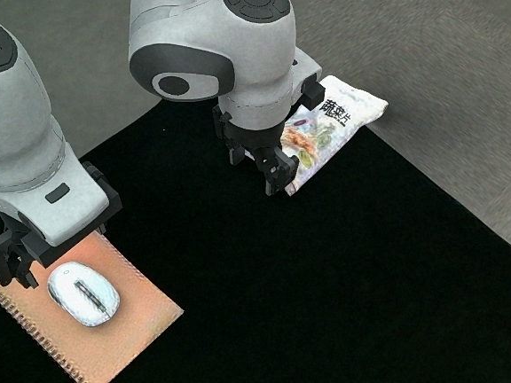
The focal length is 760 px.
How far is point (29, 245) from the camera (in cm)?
67.5
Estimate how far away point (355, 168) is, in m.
1.109
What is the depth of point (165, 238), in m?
1.027
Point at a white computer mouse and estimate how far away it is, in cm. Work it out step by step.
Location: (95, 307)
Endpoints: (54, 269), (112, 316)
Span in pixels = √((112 − 54)² + (316 − 269)²) = 75 px
Physical span ≈ 9.7 cm
Distance from the camera = focal length × physical span ÷ span in pixels = 760 × 9.7 ÷ 75 = 98.3 cm
